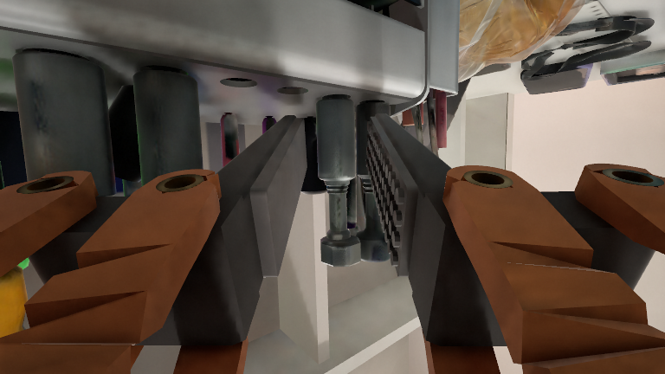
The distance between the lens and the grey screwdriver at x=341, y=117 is eleven centimetres.
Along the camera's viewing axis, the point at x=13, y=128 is thirteen centimetres out.
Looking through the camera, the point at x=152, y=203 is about three centimetres away.
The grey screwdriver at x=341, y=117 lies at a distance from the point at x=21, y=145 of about fifteen centimetres.
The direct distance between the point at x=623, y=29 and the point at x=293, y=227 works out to thirty-five centimetres.
